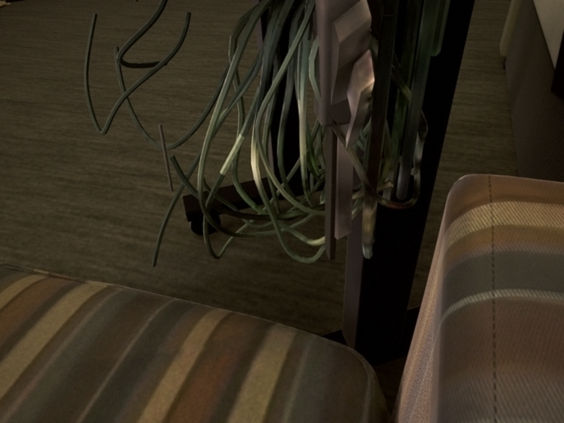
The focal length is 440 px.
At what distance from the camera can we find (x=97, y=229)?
1148 mm

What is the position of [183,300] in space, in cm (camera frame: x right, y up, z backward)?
(-9.9, -9.0, -44.7)

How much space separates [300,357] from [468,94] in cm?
145.1

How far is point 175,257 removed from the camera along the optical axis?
105.7 cm

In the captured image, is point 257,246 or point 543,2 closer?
point 257,246

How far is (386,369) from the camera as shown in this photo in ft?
2.683

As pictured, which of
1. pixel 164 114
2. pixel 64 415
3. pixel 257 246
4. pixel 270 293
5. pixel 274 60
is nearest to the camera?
pixel 274 60

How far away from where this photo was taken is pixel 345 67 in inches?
8.87

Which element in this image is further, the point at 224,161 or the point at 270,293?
the point at 224,161

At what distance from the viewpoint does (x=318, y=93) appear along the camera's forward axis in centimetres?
24.5

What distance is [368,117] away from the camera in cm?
44.8

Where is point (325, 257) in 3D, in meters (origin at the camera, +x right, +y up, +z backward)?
(0.101, -0.107, -1.030)

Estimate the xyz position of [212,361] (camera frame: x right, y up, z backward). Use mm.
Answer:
(-58, -124, -367)

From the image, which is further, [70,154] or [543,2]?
[70,154]

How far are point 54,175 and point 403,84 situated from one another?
1312mm

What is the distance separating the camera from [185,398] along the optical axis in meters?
0.343

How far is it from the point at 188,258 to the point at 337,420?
76.6 centimetres

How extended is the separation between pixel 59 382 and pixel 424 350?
0.288 meters

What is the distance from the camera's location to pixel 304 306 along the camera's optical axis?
0.932m

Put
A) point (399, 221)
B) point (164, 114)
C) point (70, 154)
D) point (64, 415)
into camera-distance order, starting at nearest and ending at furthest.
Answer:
point (64, 415) < point (399, 221) < point (70, 154) < point (164, 114)

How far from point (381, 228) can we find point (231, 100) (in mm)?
291

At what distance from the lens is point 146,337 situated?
38.8 centimetres

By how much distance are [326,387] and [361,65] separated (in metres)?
0.249
